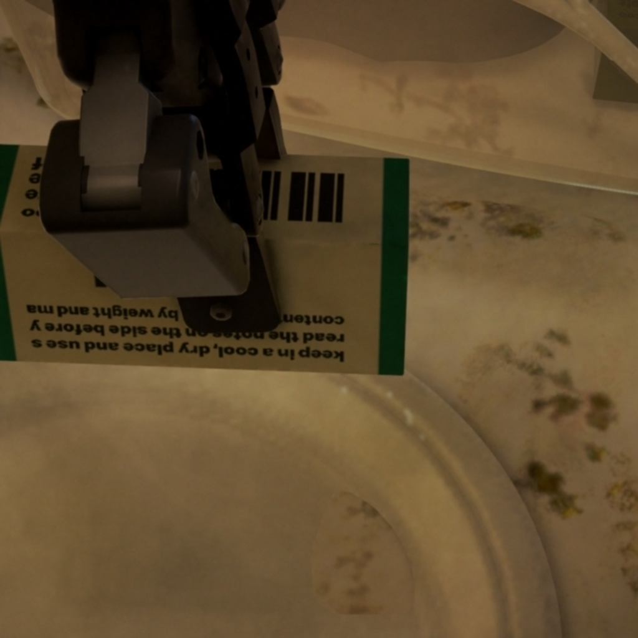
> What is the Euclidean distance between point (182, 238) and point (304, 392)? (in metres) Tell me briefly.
Roughly 0.271 m.
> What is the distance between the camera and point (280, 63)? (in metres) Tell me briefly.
0.453 m or so.
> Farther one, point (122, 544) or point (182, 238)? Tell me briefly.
Probably point (122, 544).
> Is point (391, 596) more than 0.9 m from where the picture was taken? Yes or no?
No.
